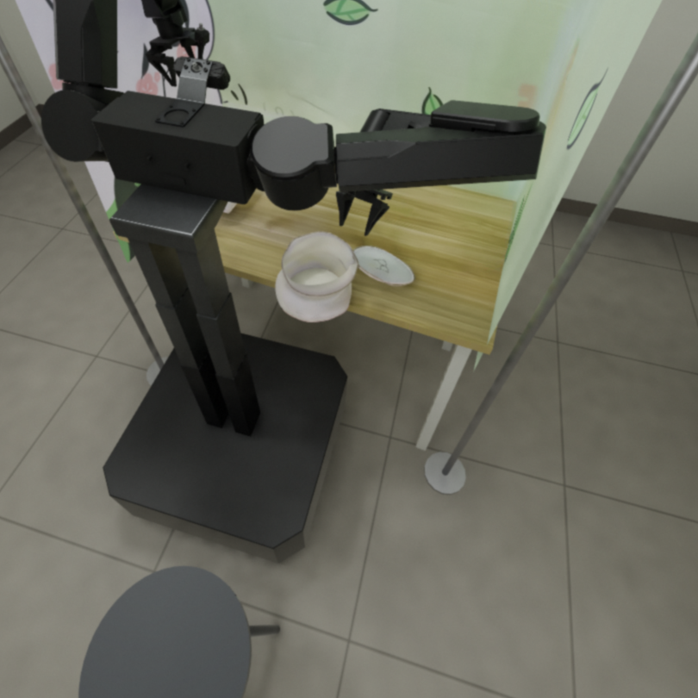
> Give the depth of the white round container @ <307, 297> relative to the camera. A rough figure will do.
101 centimeters.
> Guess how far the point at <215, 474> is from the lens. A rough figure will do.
138 centimeters.
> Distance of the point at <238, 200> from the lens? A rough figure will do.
76 centimeters.
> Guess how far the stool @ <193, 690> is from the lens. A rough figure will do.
97 centimeters.
